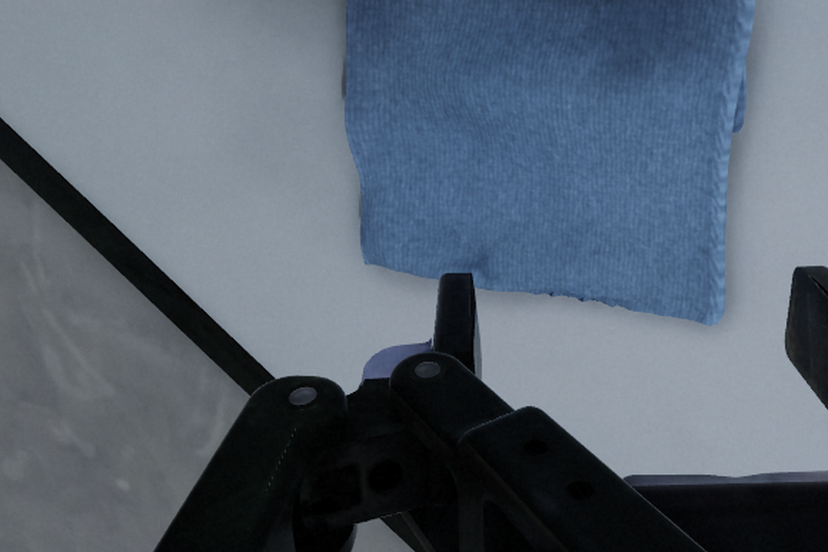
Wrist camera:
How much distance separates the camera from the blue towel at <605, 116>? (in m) 0.271 m
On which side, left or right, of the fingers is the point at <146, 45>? Left
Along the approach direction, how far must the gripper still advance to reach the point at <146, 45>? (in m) 0.201 m
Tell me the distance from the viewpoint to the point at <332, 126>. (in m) 0.328 m
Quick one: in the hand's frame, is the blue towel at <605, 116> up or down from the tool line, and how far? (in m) 0.017 m up
